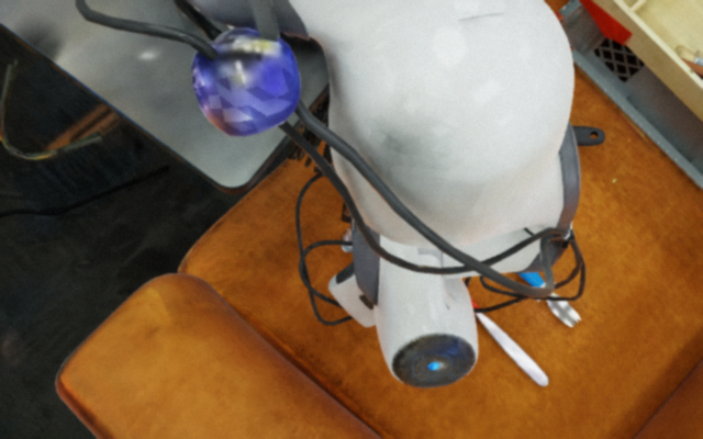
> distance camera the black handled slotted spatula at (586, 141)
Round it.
~92 cm
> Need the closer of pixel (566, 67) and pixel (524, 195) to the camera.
pixel (566, 67)
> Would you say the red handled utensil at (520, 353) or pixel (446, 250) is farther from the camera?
the red handled utensil at (520, 353)
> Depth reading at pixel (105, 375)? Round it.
~73 cm
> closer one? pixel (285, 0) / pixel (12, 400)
pixel (285, 0)
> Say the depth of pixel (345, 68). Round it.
~29 cm
